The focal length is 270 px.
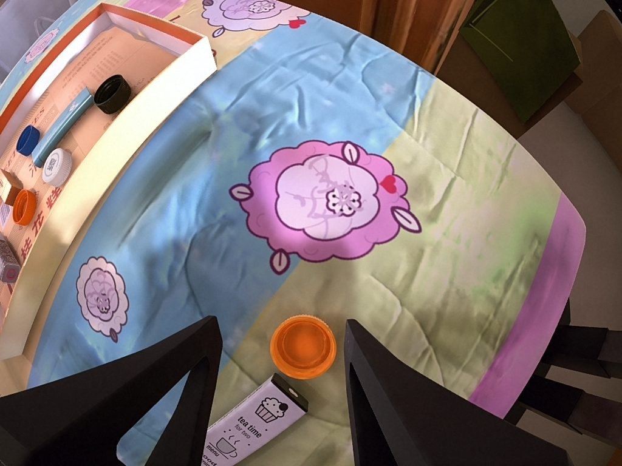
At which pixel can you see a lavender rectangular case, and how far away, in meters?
(252,433), 0.106 meters

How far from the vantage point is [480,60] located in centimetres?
34.4

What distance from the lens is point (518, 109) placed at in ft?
1.154

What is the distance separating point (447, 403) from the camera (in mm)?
34

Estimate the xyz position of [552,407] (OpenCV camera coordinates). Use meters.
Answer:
(0.336, 0.243, 0.208)

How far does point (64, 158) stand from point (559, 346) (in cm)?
64.1

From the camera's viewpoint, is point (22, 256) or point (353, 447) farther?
point (22, 256)

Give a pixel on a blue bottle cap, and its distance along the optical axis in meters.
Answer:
[27,135], 0.154 meters

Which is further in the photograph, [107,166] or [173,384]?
[107,166]

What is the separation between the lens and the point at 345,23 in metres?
0.419

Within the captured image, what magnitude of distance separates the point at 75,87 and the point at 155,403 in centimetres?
30.0

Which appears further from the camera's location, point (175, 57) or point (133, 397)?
point (175, 57)

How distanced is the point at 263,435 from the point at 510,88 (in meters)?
0.561

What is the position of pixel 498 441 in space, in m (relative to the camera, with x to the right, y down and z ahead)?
(0.025, 0.028, 0.022)

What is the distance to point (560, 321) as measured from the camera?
0.519 m

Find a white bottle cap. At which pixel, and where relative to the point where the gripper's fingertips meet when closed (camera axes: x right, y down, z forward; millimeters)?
(58, 164), offset (-182, -87, 48)

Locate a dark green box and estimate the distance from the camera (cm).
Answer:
(504, 30), 25.2 cm

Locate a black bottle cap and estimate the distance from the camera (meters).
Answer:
(111, 88), 0.156 meters

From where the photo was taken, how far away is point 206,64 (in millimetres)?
149

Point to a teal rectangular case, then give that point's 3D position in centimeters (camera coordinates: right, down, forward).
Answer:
(84, 96), at (-19.2, -11.5, 15.0)

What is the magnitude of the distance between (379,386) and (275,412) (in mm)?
91

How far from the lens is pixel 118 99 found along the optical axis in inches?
5.82

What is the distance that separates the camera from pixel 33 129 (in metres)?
0.147
